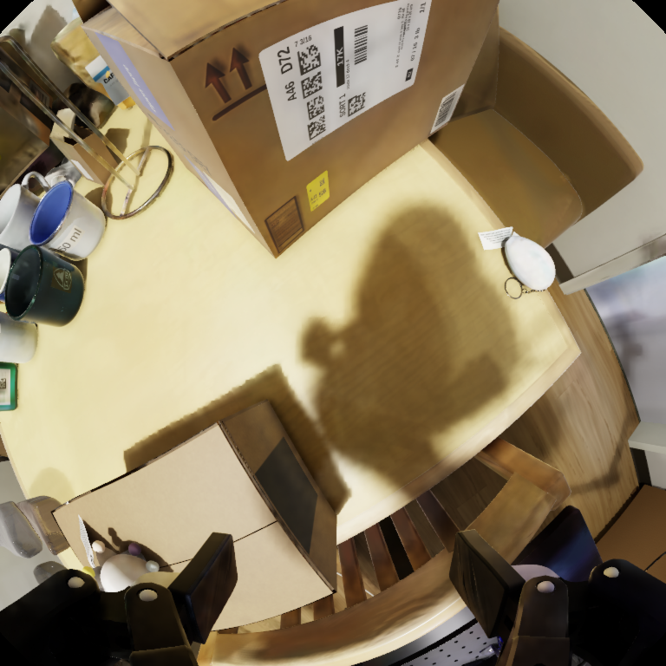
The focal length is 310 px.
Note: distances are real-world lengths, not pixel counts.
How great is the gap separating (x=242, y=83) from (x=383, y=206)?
255mm

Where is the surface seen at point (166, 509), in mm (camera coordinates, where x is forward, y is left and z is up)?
(174, 119, -127)

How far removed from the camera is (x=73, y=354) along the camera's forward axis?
13.09 inches

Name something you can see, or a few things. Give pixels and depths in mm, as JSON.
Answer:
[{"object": "metal paper towel holder", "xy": [95, 131], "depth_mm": 246}, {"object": "plush toy", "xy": [532, 271], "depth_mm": 298}, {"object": "white mug", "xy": [67, 223], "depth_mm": 276}, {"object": "dark green mug", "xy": [49, 301], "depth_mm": 276}]

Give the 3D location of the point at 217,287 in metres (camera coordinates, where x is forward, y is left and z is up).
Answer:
(0.340, 0.135, 0.053)

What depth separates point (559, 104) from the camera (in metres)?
0.527

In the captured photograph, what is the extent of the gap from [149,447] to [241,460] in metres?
0.222

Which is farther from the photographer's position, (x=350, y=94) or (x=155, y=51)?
(x=350, y=94)

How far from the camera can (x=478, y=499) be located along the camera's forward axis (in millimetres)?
1020

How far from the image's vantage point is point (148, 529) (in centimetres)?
17.1

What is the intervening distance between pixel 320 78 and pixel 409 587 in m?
0.446

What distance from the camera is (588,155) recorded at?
0.557 meters

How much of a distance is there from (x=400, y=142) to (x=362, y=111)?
0.407ft

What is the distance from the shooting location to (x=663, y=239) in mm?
519

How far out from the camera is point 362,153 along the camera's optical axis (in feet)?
0.919

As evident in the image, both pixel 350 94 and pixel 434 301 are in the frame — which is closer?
pixel 350 94

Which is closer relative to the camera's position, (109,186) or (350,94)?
(350,94)

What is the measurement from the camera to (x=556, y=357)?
1.058ft
